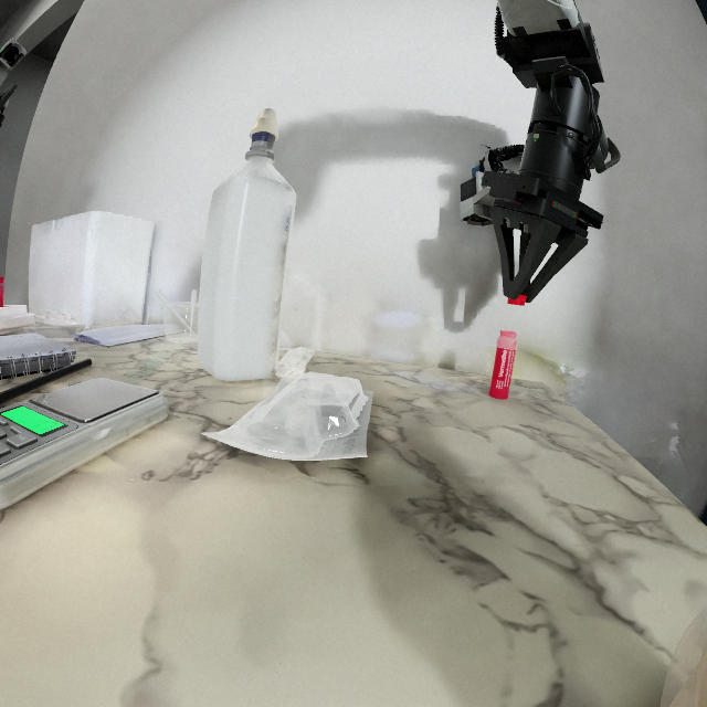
> Along the viewing direction, how far away is the black pencil located at column 42, row 379?
182 mm
> Estimate the distance between the camera and the silver digital scale located at column 75, row 413.
124 mm
> Is the spot at column 119, row 306 set back farther from the camera than the open red vial located at column 508, row 340? (yes/no)
Yes
> Please report the distance between the lens and the white plastic bottle located at column 248, row 347.
264 mm
> If I'm looking through this camera, how far away is the clear plastic packet located at column 329, row 407?
183 mm
